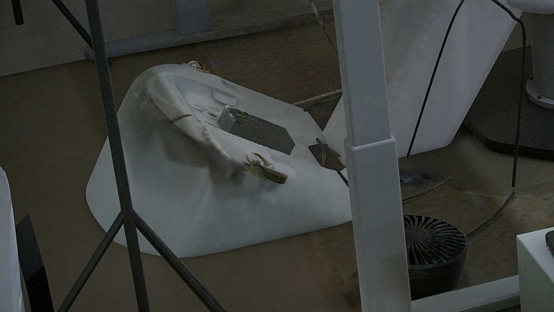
Prompt: Answer this for the image: the spot at pixel column 223, row 166 closer to the camera than the spot at pixel column 192, row 58? True or false?
Response: True.

Prompt: Answer this for the image: the spot at pixel column 440, row 291 closer to the camera than the spot at pixel column 74, row 111? True or false?
Response: True.

Prompt: Answer this for the image: the spot at pixel column 192, row 168 closer to the camera than the spot at pixel column 91, row 115? True or false?
Response: True.

Prompt: How far does the spot at pixel column 223, row 166 sit from the spot at pixel column 91, row 115? Round it.
Response: 0.7m.

Prompt: Work out how far the spot at pixel column 334, row 73 is from the camera's viewpoint. Round it.
Response: 4.3m.

